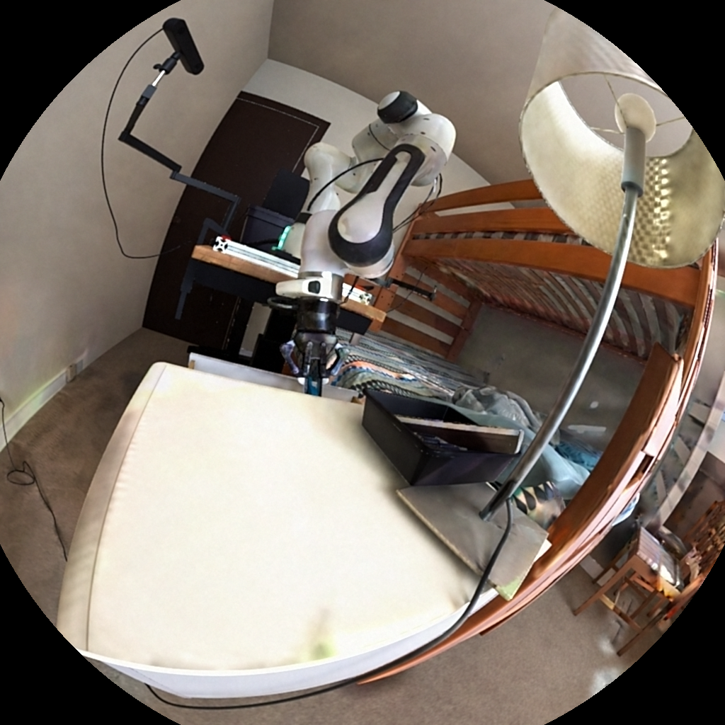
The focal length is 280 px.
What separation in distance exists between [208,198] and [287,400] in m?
2.073

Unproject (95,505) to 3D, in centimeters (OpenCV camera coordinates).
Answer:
(-17.1, 9.2, 10.3)

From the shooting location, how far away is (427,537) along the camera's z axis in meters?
0.213

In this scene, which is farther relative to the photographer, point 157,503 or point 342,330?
point 342,330

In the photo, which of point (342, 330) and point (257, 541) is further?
point (342, 330)

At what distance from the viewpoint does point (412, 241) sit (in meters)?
2.053

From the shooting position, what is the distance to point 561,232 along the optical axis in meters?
0.889

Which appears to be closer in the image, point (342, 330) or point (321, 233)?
point (321, 233)

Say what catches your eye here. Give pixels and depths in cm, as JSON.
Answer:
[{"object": "table lamp cord", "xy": [464, 618], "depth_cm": 13.5}, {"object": "black tray", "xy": [377, 410], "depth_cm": 34.0}]

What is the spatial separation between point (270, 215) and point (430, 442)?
1222 millimetres

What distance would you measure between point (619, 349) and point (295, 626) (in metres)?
2.080

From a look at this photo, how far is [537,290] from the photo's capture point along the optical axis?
147.0cm

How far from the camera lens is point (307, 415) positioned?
1.133 ft

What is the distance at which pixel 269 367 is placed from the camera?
0.811 meters

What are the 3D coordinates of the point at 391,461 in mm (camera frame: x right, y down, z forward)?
(32, 109, 295)

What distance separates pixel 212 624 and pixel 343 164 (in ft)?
3.160

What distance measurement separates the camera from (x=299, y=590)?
12.6cm

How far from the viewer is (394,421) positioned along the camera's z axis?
0.288 metres
